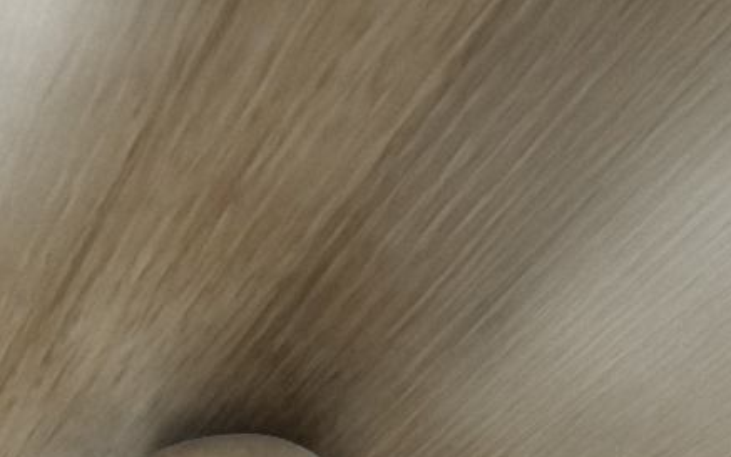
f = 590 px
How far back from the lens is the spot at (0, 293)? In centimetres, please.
About 11.4 cm.

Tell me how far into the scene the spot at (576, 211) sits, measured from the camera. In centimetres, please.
About 13.9 cm.

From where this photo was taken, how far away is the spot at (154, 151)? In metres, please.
About 0.113 m.

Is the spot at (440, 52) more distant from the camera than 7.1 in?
No.

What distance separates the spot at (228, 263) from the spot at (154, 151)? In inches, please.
About 1.1 in.

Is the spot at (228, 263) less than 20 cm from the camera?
Yes.

